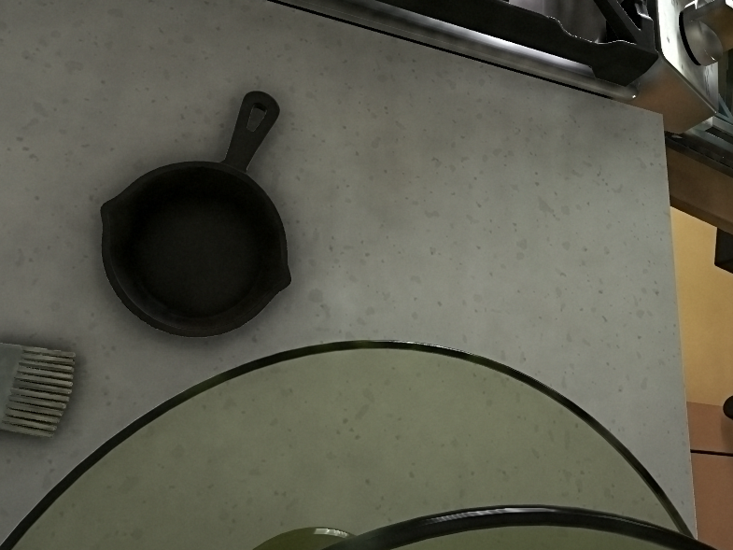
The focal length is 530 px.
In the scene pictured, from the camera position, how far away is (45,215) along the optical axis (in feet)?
0.880

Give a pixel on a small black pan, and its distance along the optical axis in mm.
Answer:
(232, 246), 294 mm

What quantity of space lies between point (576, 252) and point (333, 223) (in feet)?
0.577

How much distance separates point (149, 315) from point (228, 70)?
165 mm

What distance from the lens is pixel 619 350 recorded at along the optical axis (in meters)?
0.370

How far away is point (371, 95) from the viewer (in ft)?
1.163

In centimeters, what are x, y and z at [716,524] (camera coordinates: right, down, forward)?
(93.0, 66.6, 147.2)

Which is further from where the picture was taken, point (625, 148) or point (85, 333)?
point (625, 148)

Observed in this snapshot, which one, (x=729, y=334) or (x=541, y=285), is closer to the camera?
(x=541, y=285)

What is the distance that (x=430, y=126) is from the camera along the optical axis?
1.195ft

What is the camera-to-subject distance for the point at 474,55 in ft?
1.281

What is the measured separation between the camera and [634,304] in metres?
0.384

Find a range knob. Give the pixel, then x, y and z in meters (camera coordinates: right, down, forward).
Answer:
[706,32], at (0.263, -0.189, 0.432)

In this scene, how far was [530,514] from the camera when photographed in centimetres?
8.7

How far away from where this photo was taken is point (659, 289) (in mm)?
396

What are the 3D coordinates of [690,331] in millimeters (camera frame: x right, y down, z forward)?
(940, 166, 1608)

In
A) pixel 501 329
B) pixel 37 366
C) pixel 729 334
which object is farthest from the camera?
pixel 729 334

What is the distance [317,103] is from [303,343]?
0.509 ft

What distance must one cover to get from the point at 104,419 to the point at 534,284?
273 millimetres
